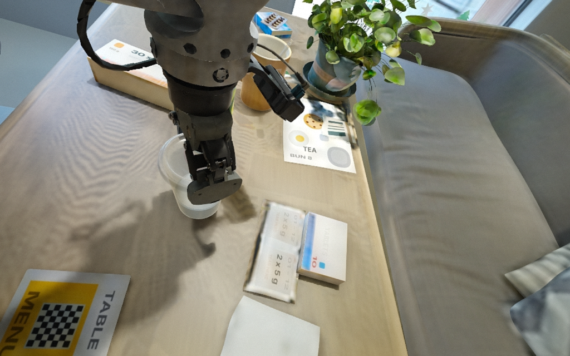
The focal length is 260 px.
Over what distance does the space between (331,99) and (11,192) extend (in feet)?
2.047

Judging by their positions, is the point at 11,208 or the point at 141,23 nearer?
the point at 11,208

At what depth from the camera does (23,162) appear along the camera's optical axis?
1.248 ft

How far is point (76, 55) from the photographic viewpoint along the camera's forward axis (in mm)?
532

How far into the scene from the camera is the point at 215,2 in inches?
5.67

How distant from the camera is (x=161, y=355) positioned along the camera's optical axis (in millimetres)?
298

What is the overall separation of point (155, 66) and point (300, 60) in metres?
0.411

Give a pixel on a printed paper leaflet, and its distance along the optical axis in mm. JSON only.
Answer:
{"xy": [323, 151], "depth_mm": 561}

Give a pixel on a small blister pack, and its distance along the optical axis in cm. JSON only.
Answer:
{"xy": [271, 18], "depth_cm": 79.3}

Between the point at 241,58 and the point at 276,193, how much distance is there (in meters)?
0.300

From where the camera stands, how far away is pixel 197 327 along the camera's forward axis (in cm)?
32.2

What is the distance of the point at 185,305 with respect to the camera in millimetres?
333

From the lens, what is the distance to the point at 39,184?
1.211 feet

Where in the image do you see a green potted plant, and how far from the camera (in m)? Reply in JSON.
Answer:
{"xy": [349, 55], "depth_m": 0.597}

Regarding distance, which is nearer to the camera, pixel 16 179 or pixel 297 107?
pixel 297 107

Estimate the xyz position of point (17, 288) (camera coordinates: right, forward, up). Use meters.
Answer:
(-0.303, 0.297, -0.125)

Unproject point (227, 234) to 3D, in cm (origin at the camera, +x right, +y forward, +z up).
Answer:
(-8.7, 40.1, -8.6)

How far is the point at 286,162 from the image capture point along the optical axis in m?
0.517

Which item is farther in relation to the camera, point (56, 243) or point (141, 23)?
point (141, 23)

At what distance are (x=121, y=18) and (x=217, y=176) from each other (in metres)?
0.634
